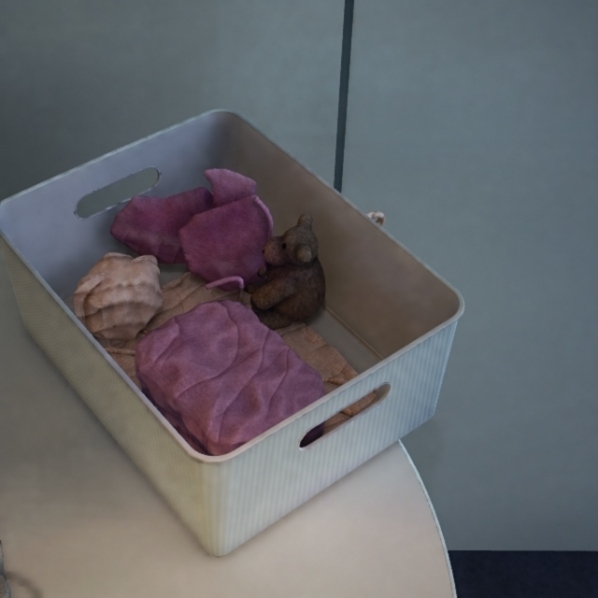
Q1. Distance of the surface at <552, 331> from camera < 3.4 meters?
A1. Yes.

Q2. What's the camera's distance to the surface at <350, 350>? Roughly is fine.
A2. 1.1 meters.

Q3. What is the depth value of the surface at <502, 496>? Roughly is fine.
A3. 2.0 meters.

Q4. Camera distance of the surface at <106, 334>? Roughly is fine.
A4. 1.1 meters.

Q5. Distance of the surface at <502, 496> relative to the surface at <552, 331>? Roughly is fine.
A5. 0.5 meters.

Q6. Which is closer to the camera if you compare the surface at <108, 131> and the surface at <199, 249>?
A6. The surface at <199, 249>.

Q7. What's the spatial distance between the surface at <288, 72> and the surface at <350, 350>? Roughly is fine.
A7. 0.4 meters.

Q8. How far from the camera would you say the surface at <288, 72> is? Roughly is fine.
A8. 1.3 meters.

